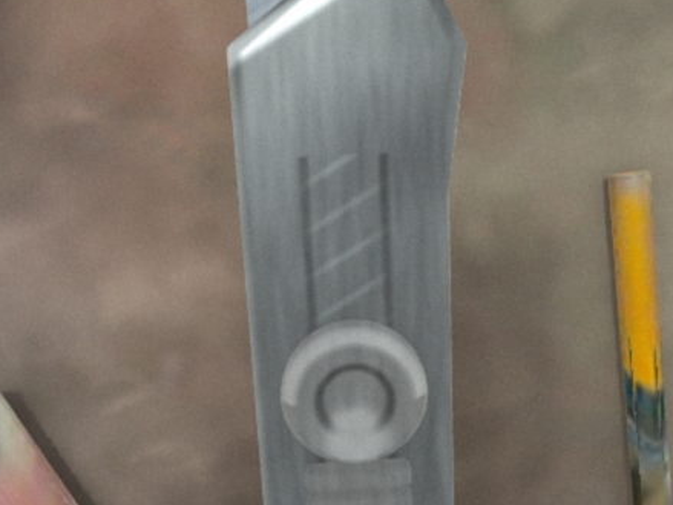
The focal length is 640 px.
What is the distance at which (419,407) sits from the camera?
0.209 ft

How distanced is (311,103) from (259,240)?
14 mm

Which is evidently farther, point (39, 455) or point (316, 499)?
point (39, 455)

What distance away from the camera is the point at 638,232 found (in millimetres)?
118

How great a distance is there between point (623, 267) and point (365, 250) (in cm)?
7.8

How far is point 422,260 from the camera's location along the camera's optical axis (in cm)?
6.4

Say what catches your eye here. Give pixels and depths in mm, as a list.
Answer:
- yellow pencil (652, 488): 128 mm

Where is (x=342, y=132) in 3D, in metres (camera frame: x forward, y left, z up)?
(0.062, -0.001, 0.012)

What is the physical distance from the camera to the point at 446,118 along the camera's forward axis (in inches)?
2.42

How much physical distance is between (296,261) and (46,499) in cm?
9.2

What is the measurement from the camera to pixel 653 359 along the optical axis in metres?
0.123

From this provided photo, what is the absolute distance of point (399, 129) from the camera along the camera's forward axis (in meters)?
0.062

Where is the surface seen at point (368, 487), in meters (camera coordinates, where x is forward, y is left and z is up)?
(0.066, -0.003, -0.024)

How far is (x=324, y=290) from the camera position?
64mm

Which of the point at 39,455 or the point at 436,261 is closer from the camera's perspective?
the point at 436,261

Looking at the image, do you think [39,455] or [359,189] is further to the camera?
[39,455]

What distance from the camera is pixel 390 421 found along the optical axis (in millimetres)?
63
